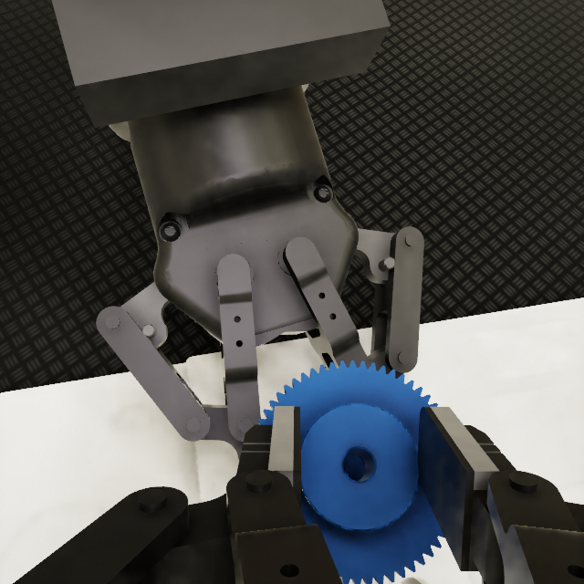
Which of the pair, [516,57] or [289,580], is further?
[516,57]

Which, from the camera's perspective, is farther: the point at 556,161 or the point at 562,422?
the point at 556,161

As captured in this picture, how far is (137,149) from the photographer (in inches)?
8.05

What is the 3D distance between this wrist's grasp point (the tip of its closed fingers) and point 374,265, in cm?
10.1

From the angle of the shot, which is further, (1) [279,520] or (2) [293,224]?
(2) [293,224]

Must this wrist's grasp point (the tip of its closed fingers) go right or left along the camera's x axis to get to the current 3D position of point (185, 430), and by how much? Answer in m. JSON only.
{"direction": "left", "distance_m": 0.057}

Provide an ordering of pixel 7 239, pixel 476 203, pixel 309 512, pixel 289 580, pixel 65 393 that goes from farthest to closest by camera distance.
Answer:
pixel 476 203, pixel 7 239, pixel 65 393, pixel 309 512, pixel 289 580

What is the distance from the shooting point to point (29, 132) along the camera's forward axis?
346 millimetres

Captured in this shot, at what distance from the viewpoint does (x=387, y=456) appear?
0.479 feet

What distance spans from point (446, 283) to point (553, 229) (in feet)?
0.264

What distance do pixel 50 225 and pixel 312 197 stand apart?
0.180 metres

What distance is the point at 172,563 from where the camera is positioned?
0.089 metres

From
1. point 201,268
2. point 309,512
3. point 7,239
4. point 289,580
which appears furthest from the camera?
point 7,239

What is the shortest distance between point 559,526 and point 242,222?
0.501 ft

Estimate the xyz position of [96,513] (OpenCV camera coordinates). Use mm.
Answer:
(-88, 99, 240)

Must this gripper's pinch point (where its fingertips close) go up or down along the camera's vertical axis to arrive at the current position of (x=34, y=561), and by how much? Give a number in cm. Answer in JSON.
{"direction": "down", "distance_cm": 7.5}

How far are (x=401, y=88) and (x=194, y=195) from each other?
244mm

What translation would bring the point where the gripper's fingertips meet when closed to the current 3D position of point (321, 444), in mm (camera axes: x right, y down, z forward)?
(-10, 1, 9)

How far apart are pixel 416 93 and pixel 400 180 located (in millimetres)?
78

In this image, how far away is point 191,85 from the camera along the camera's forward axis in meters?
0.156

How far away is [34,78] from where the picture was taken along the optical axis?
0.367 m

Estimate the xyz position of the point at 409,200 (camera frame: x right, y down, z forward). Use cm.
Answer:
(7.3, -5.7, 33.3)

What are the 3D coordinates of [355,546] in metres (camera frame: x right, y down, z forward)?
(0.018, 0.070, 0.148)

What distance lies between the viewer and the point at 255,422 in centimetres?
19.9

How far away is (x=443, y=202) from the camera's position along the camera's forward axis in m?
0.333

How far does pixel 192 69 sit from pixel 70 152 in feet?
0.735

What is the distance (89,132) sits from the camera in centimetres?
34.8
